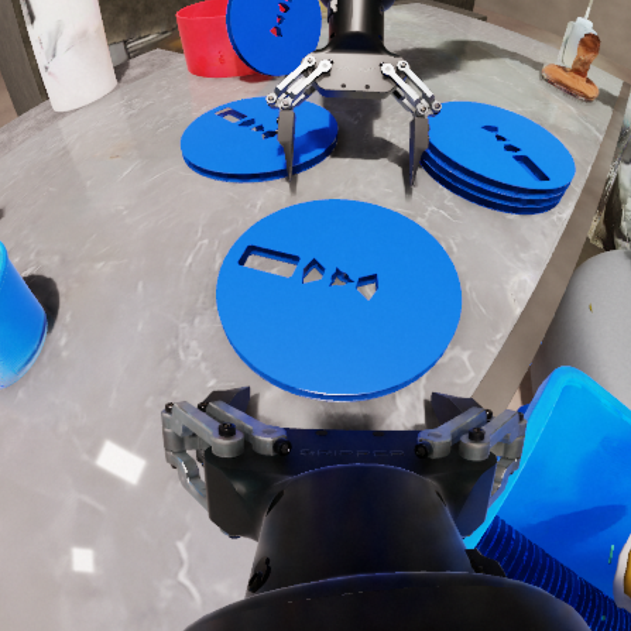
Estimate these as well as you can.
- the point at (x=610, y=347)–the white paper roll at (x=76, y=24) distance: 90.7 centimetres
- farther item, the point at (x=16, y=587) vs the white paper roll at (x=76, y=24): the white paper roll at (x=76, y=24)
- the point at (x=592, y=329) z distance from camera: 47.3 centimetres
